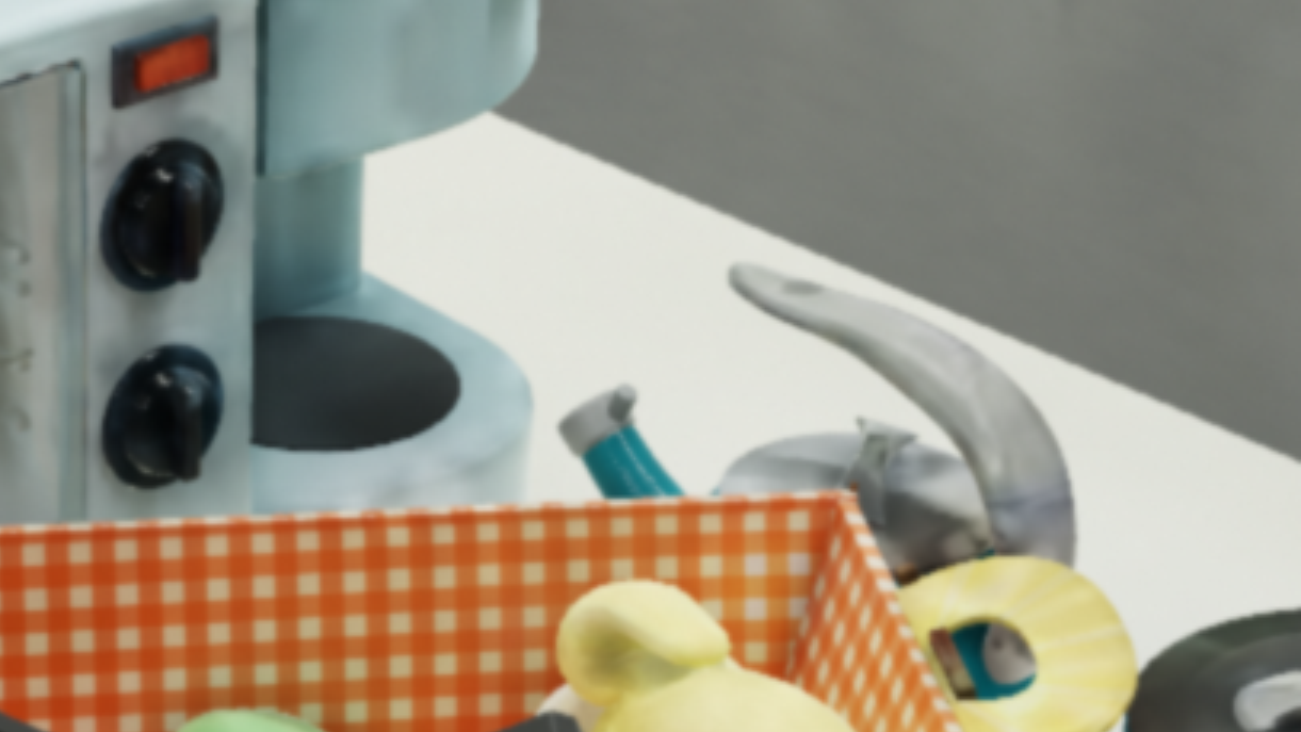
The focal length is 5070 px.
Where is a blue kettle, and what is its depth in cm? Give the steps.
Pixel: (1021, 497)
Edge pixels: (830, 287), (1076, 556)
Span in pixels = √((1076 − 830)² + (556 − 287)²) = 365 px
True span ≈ 8.8 cm
Depth = focal length × true span ÷ span in pixels = 5070 × 8.8 ÷ 365 = 122.2 cm
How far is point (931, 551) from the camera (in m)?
1.21
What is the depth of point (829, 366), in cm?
146.7
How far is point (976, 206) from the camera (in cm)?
204.7
